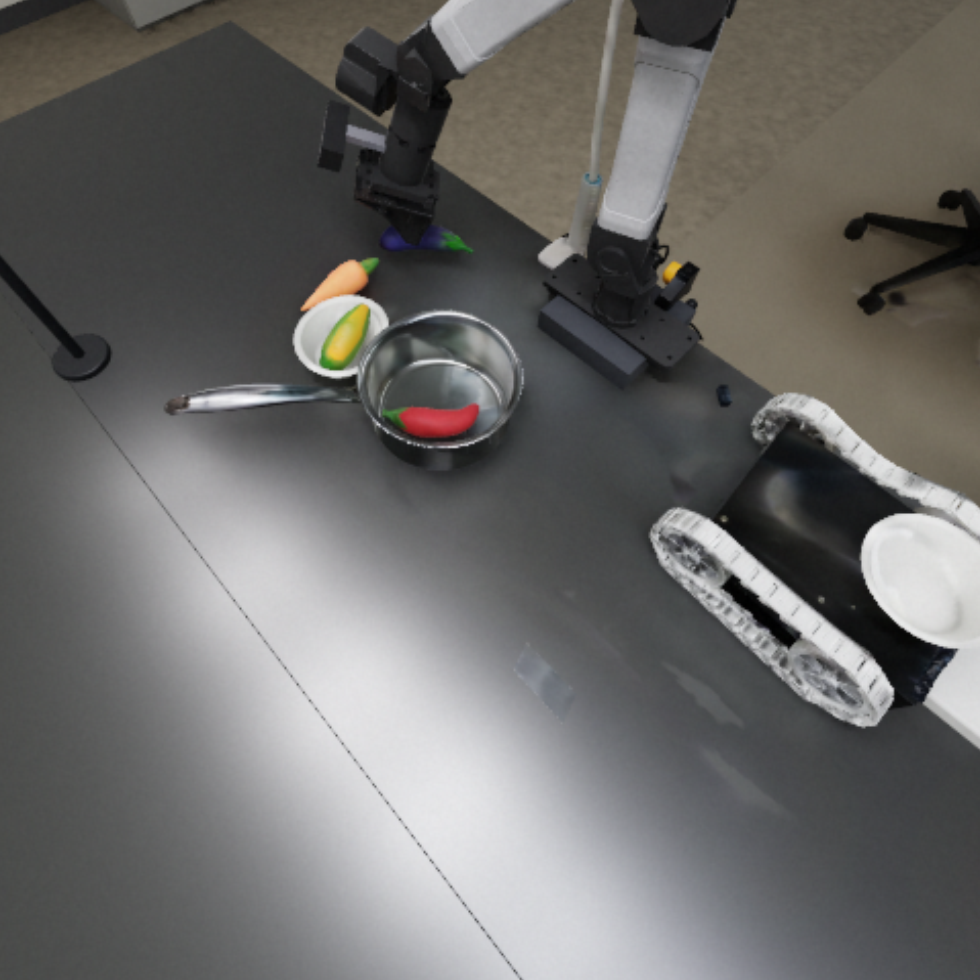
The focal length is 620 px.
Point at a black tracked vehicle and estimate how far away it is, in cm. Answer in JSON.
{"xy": [821, 520], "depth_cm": 60.4}
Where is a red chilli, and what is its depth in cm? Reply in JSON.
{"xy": [408, 416], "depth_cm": 70.8}
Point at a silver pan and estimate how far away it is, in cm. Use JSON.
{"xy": [469, 344], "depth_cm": 75.2}
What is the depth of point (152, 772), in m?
0.557
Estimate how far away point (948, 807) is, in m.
0.539
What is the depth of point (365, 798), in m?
0.545
